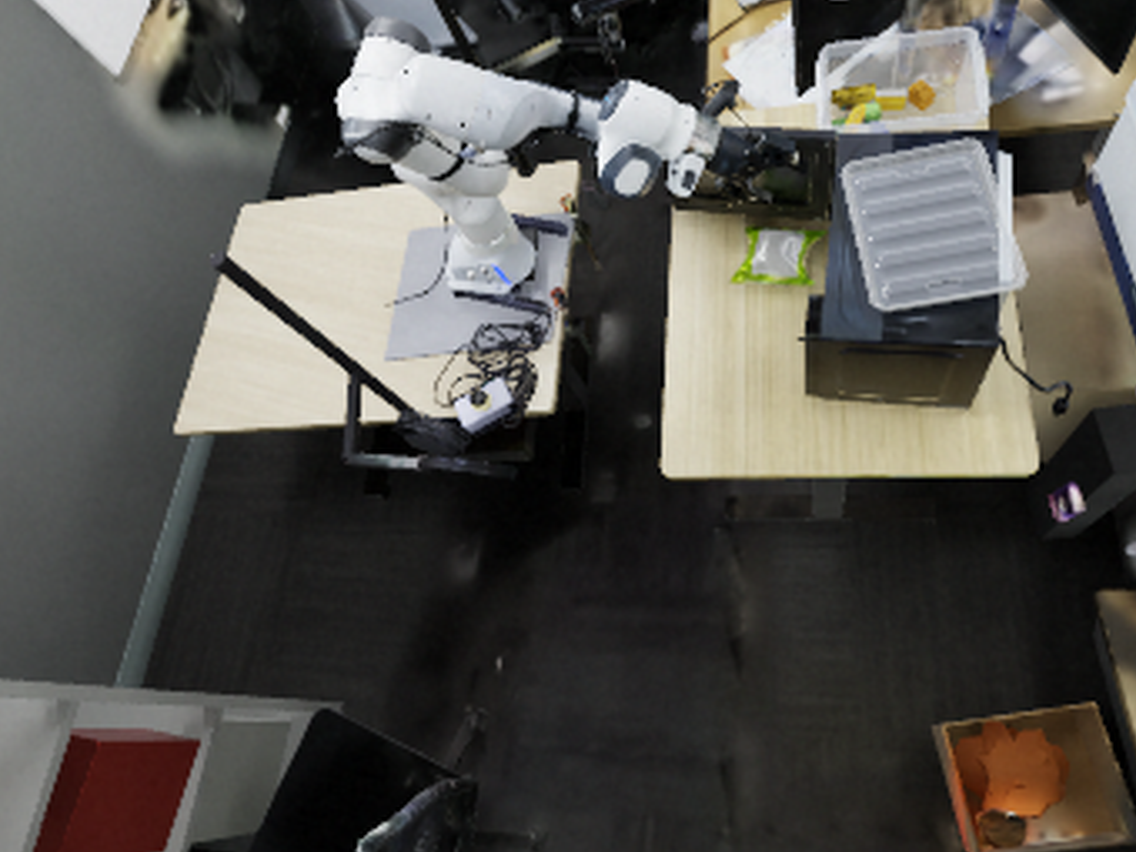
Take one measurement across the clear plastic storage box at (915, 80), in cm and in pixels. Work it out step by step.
Real size ≈ 32.7 cm
Opposite edges: (816, 85), (985, 77)
Size in pixels = √((985 − 816)² + (85 − 77)²) = 169 px
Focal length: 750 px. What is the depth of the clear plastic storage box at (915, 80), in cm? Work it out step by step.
Depth = focal length × real size / size in pixels = 750 × 32.7 / 169 = 145.1 cm
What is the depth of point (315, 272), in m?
2.03
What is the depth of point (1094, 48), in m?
1.68
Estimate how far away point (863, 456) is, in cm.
139.4
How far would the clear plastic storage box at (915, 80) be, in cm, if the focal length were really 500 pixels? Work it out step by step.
Depth = focal length × real size / size in pixels = 500 × 32.7 / 169 = 96.7 cm
